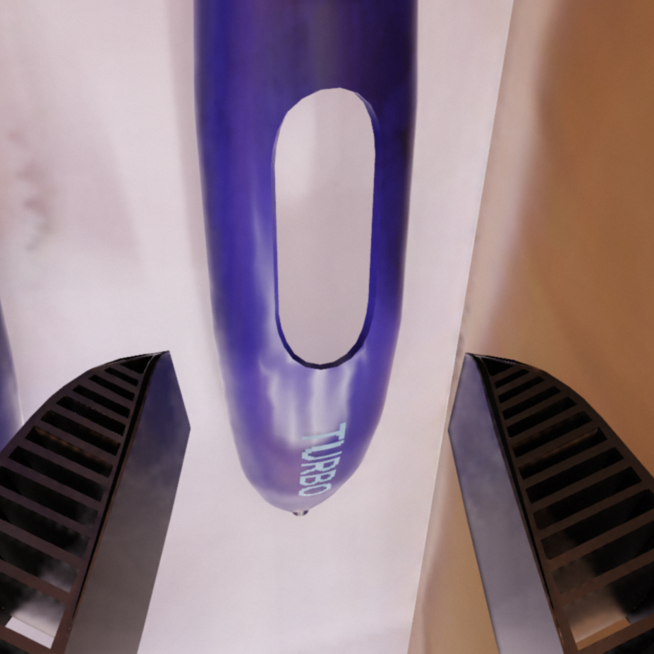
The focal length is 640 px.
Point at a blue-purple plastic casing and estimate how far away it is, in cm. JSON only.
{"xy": [275, 21], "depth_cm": 8.7}
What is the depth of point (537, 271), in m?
0.132
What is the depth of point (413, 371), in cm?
16.3
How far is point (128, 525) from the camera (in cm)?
8.8
